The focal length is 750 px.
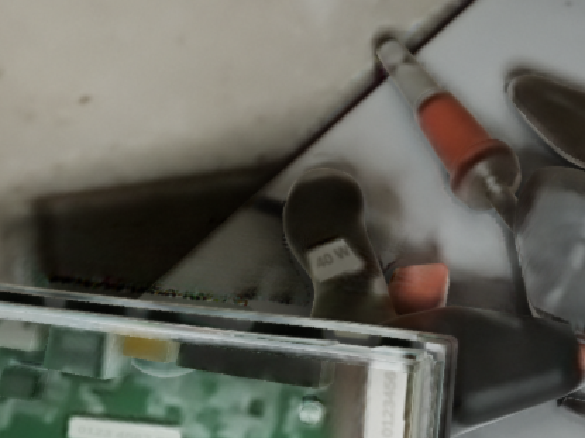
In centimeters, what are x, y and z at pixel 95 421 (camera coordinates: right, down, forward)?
(-5.8, 6.1, 22.6)

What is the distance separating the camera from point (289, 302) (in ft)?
1.027

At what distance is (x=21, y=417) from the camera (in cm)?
23.4

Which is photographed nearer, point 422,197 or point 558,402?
point 558,402

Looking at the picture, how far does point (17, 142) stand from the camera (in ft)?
1.027

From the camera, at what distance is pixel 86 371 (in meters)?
0.215

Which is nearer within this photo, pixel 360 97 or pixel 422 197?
pixel 422 197

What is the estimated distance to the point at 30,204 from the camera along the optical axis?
1.085ft

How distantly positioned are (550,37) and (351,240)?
0.185 m

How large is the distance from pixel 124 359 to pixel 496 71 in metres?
0.252

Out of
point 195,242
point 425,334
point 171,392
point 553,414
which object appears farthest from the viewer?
point 195,242

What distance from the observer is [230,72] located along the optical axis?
1.251 ft

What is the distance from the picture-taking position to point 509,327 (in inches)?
9.78

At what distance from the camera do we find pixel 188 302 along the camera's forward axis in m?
0.323

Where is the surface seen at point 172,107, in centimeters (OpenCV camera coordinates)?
(-5.6, -5.2, 36.4)

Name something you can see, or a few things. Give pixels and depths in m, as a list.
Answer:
- orange handled soldering iron [468, 166]: 0.306 m

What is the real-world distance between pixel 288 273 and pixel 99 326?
130mm

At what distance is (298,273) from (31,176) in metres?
0.118
